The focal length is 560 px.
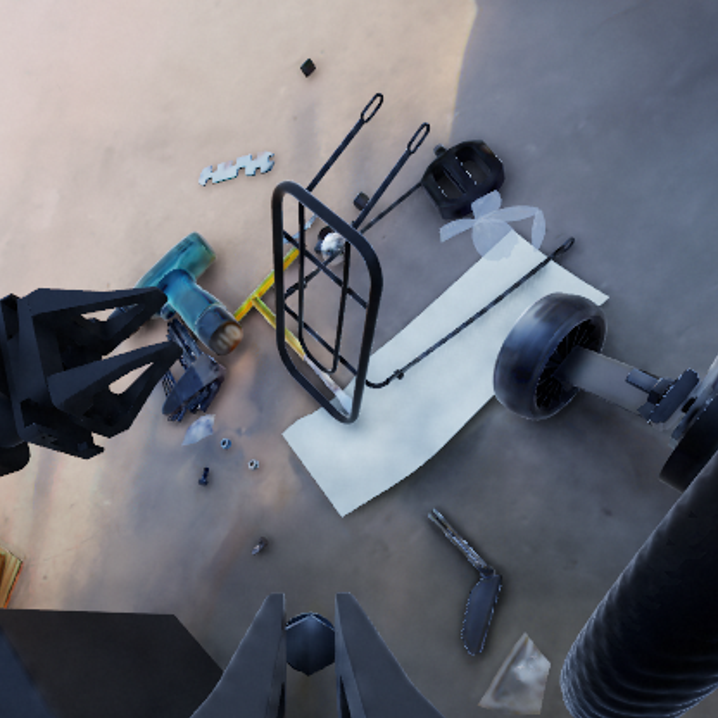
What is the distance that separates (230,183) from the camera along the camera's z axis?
85.0 cm

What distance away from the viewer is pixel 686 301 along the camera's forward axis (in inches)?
20.79

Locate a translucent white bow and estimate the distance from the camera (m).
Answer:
(496, 230), 0.613 m

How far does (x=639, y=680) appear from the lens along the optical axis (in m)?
0.19

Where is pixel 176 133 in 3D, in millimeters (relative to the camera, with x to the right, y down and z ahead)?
(-298, -315, 953)

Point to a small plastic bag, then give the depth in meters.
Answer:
(529,687), 0.417 meters

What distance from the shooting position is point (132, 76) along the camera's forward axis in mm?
1074

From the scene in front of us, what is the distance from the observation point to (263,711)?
5.9cm

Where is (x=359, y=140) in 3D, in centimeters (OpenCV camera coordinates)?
(-1.1, -23.9, 77.6)

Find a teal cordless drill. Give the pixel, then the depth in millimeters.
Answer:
[182, 264], 762 millimeters

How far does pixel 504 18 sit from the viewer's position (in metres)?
0.76

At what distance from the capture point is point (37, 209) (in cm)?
104.7

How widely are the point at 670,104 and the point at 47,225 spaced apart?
36.50 inches

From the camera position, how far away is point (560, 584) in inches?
17.90

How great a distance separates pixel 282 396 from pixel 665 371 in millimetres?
381

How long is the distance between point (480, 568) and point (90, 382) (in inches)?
13.86

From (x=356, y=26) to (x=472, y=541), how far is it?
70.1 centimetres
